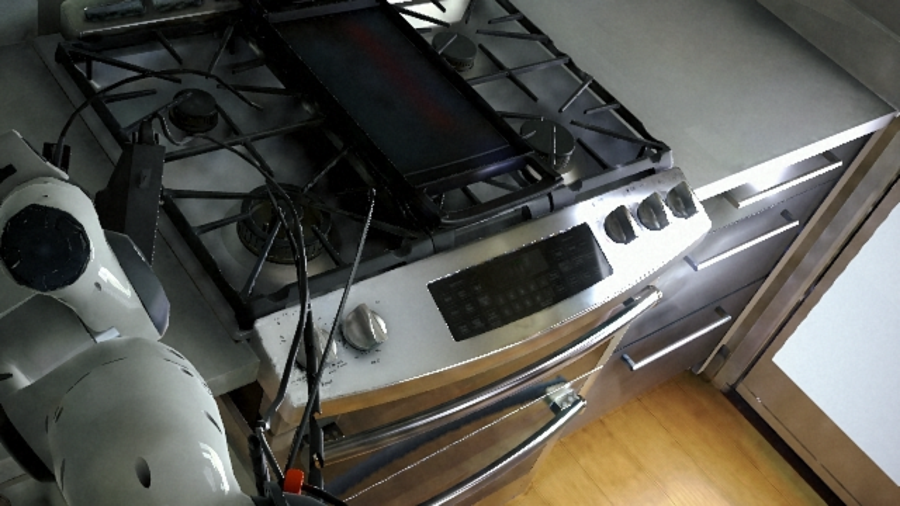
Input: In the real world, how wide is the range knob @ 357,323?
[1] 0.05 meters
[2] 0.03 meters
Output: 1
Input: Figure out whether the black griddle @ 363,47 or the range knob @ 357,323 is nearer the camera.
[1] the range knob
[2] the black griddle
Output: 1
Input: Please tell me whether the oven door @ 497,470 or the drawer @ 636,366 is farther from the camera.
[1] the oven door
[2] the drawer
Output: 2
